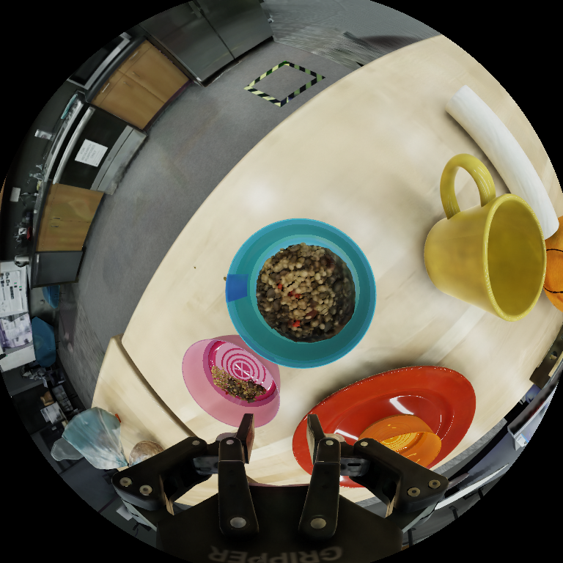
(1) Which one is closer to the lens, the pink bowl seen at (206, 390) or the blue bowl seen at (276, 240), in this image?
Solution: blue bowl
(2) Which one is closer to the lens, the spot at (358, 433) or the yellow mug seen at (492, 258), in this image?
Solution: yellow mug seen at (492, 258)
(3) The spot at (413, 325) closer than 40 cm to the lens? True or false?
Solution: True
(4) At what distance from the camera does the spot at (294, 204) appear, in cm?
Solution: 19.8
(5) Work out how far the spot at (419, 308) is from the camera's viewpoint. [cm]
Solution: 17.7
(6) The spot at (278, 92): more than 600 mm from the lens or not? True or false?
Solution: True
